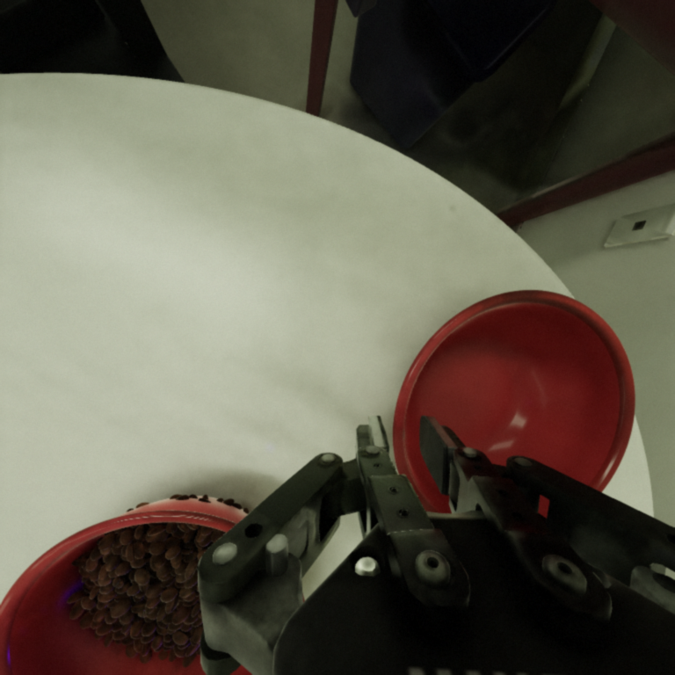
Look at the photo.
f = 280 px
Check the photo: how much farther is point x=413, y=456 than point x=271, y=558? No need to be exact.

13 centimeters.

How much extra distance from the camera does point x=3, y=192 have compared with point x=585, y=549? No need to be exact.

8 centimeters.

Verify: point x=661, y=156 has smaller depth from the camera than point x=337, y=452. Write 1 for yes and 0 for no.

0

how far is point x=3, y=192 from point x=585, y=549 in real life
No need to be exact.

32 centimeters.

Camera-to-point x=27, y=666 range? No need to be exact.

16 centimeters.

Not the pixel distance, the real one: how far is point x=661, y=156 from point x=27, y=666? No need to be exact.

105 centimeters.

